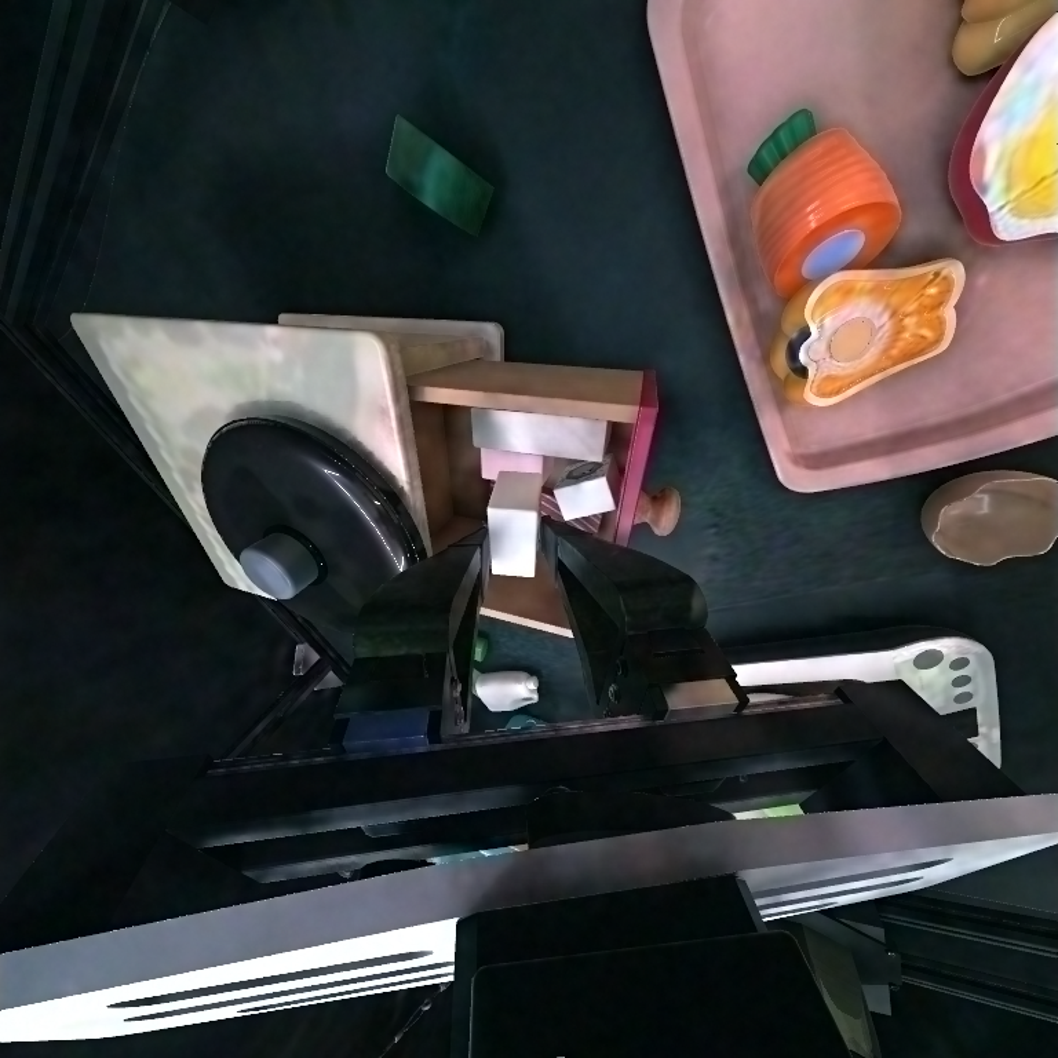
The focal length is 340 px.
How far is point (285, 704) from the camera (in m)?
0.39
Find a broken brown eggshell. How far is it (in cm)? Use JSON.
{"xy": [952, 517], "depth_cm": 17.3}
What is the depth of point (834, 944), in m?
0.35
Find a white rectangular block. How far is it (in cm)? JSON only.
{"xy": [514, 518], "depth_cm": 12.9}
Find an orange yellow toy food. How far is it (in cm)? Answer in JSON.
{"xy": [820, 342], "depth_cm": 13.5}
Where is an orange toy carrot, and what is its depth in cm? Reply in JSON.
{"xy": [795, 170], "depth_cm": 11.3}
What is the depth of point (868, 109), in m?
0.12
